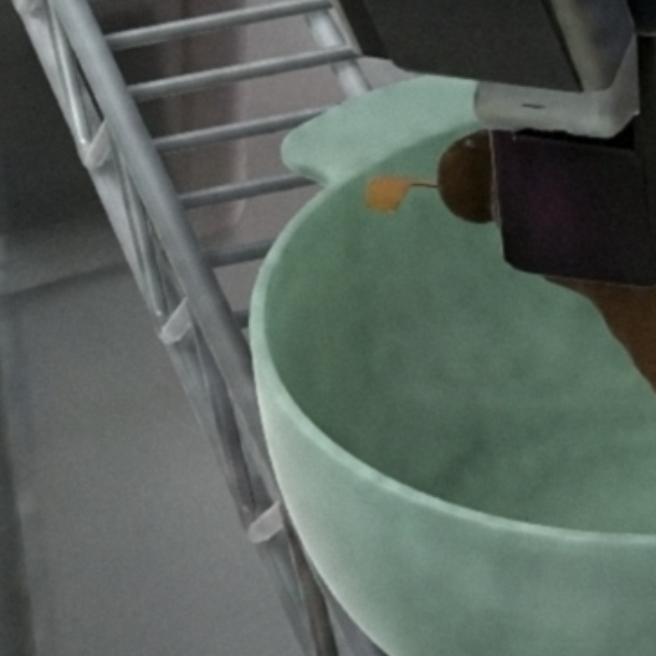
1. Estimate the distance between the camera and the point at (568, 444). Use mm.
701 mm
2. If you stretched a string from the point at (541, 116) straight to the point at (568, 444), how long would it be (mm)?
185 mm
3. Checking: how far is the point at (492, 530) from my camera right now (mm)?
602 mm
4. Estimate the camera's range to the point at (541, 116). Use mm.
521 mm
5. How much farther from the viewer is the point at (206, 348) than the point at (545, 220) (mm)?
199 mm
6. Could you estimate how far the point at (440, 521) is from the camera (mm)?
607 mm
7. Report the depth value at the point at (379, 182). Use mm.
558 mm
